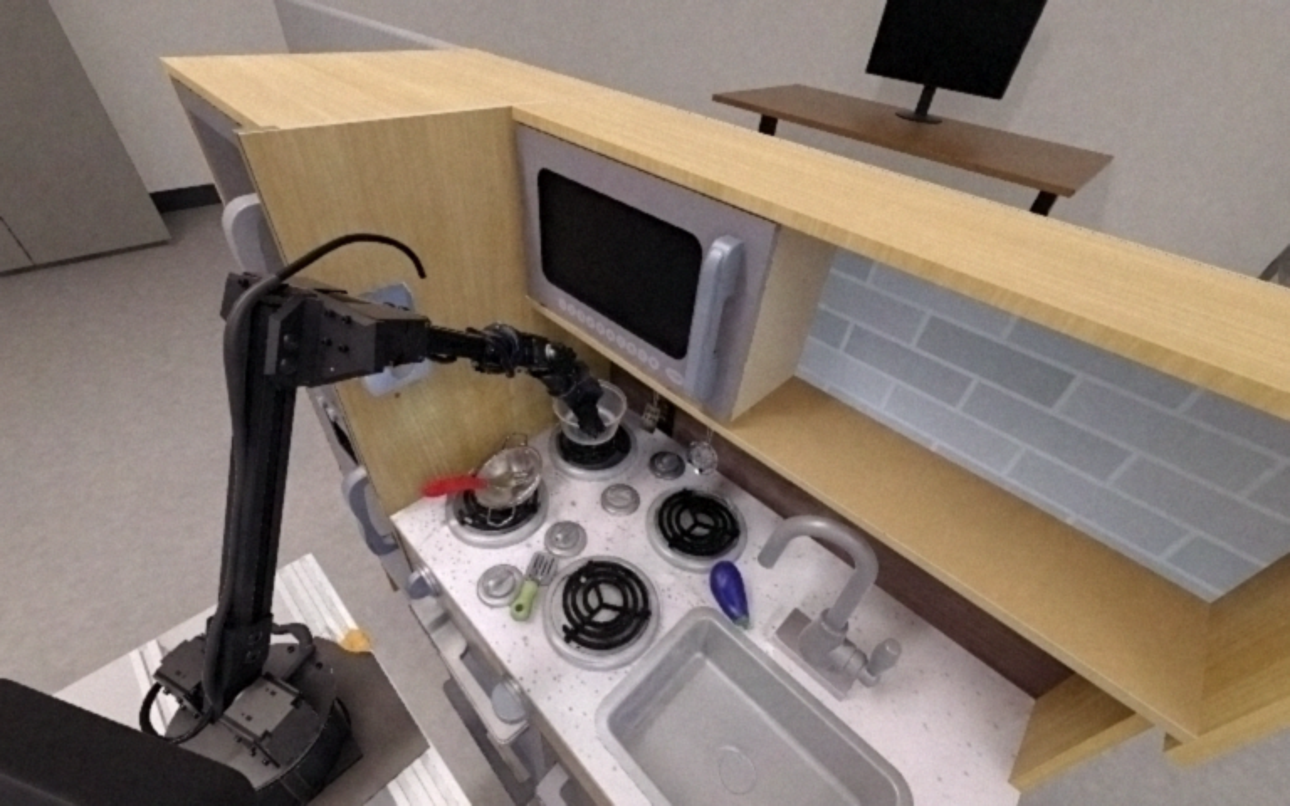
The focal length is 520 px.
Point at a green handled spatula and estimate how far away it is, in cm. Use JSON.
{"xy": [526, 598], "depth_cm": 57.8}
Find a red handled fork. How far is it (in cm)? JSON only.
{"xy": [444, 487], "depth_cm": 65.4}
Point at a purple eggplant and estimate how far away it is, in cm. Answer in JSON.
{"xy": [733, 591], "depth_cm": 58.9}
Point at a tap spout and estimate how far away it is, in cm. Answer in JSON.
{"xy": [865, 558], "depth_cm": 45.2}
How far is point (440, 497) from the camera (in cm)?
69.7
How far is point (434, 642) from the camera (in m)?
0.682
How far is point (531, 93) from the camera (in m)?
0.564
